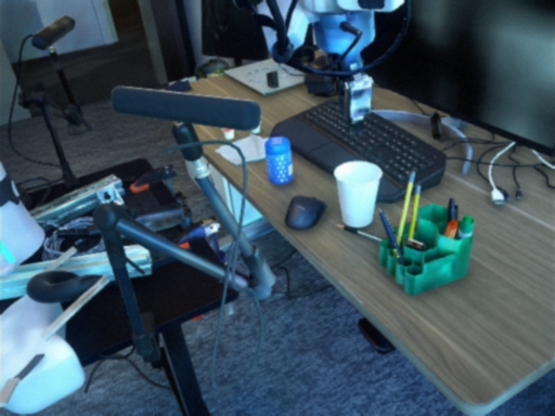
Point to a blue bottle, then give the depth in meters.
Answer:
(283, 158), 1.050 meters

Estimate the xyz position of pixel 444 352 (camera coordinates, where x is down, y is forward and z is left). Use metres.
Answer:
(0.204, 0.671, -0.236)

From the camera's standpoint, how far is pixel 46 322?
27.06 inches

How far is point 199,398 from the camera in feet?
4.158

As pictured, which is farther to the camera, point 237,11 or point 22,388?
point 237,11

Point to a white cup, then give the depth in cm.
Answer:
(357, 187), 86.8 cm

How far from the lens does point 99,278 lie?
658mm

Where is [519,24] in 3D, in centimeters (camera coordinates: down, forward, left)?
(-33.8, 87.6, -44.5)

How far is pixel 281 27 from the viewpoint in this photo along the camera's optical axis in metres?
0.469

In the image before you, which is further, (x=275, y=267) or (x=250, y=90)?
(x=275, y=267)

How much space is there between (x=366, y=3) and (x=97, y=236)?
63.1cm

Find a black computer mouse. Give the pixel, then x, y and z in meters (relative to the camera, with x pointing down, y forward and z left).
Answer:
[306,208], at (0.001, 0.939, -0.057)

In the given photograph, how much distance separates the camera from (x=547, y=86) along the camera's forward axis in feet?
2.836

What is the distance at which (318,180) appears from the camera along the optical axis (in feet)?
3.591

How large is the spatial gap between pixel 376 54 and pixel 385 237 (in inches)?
23.53

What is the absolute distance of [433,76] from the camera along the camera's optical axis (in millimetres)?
1111

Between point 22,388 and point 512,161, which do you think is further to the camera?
point 512,161

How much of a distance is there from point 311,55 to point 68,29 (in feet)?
3.000

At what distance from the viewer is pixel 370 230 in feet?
3.022

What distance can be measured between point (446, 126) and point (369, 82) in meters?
0.723
